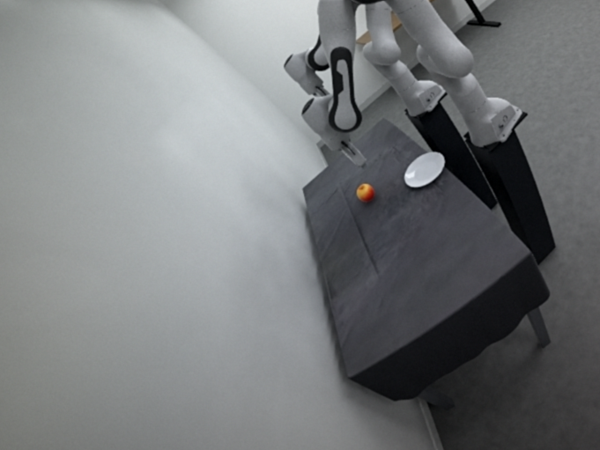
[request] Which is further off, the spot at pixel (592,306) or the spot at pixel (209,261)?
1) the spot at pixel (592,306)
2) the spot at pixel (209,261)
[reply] 1
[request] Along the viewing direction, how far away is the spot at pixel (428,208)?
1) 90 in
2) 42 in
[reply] 2
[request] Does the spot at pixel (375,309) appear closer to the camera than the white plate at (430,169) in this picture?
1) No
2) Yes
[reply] 2
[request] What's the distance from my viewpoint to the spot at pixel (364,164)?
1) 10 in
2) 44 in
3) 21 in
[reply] 2
